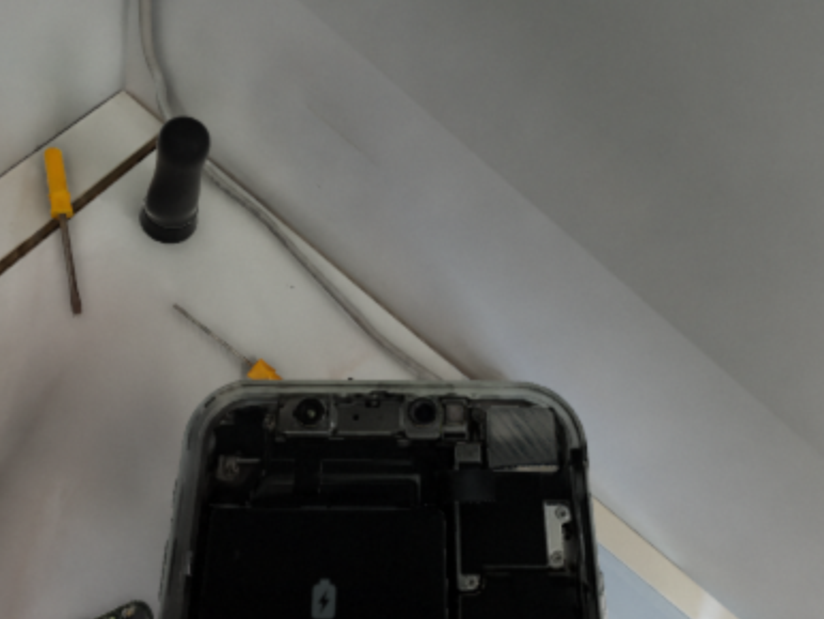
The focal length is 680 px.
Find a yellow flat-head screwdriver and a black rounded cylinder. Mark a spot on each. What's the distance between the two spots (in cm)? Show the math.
Yellow flat-head screwdriver: at (54, 176), depth ≈ 52.4 cm
Black rounded cylinder: at (173, 201), depth ≈ 49.3 cm
Offset in the image plane ≈ 10.5 cm
Depth offset = 52.4 - 49.3 = 3.1 cm
Total distance = √(offset in the image plane² + depth offset²) = √(10.5² + 3.1²) = 10.9 cm
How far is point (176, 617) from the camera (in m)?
0.115
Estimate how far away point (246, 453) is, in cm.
12.8
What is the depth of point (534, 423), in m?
0.128
